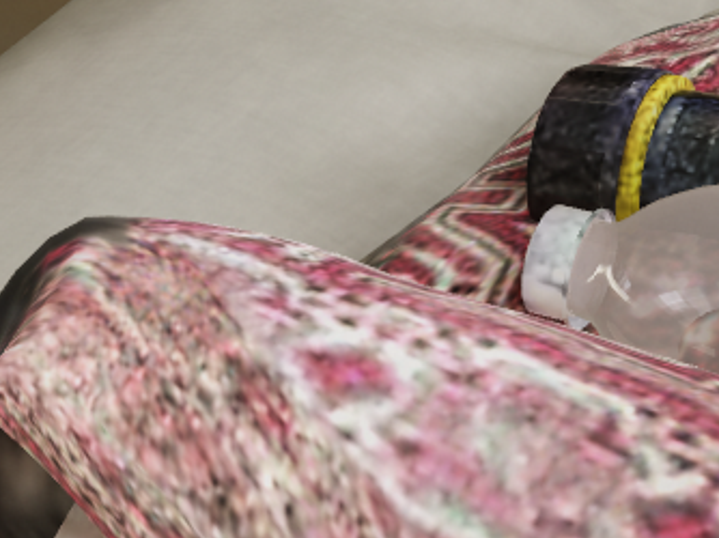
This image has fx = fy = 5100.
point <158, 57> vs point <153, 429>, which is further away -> point <158, 57>
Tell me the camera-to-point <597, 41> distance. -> 1.54 m
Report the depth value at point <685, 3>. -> 1.56 m
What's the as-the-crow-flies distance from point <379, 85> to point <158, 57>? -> 0.07 m
